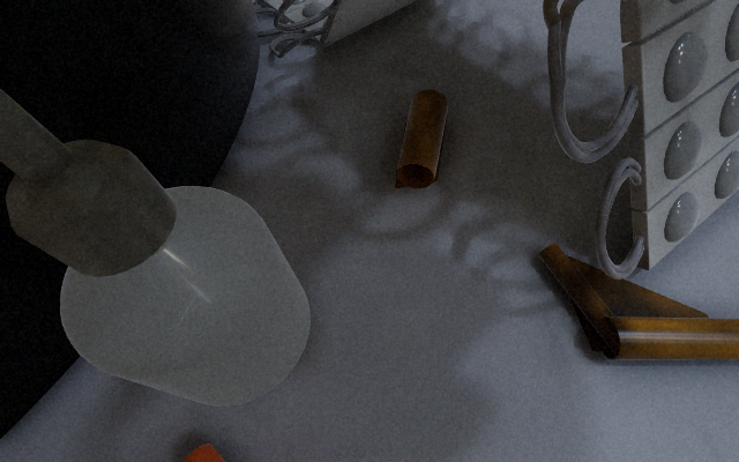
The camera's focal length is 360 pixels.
the white domed sheet @ (702, 109) depth (from camera):
88 mm.
depth to the white glue bottle @ (194, 337):
61 mm.
deeper object, the spot at pixel (215, 68) vs the spot at pixel (83, 84):
The spot at pixel (215, 68).
